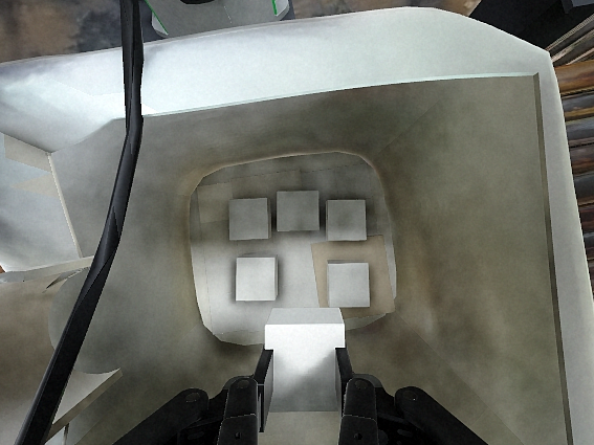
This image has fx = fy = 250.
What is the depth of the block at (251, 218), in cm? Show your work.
True size: about 4.8 cm
Edges: (229, 219), (271, 218)
Apparent size = sqrt((271 - 229)^2 + (219 - 218)^2) = 42 px
Depth = focal length * true size / apparent size = 250 * 4.8 / 42 = 28.6 cm
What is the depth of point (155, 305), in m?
0.244
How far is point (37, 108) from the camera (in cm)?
9.2
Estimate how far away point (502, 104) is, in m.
0.133
